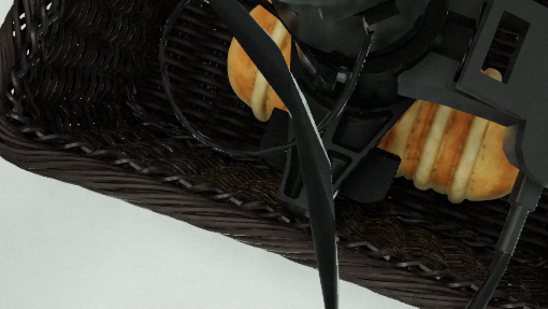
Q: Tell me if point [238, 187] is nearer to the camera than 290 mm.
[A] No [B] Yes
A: [A]
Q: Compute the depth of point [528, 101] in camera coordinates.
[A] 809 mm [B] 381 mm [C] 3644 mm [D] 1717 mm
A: [B]
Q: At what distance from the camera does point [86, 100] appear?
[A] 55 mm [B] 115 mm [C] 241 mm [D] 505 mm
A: [D]
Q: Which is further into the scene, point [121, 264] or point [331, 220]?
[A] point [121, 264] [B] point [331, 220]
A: [A]
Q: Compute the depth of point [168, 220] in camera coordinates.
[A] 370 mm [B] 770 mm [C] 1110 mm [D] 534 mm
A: [D]
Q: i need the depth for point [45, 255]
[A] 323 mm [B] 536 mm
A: [B]
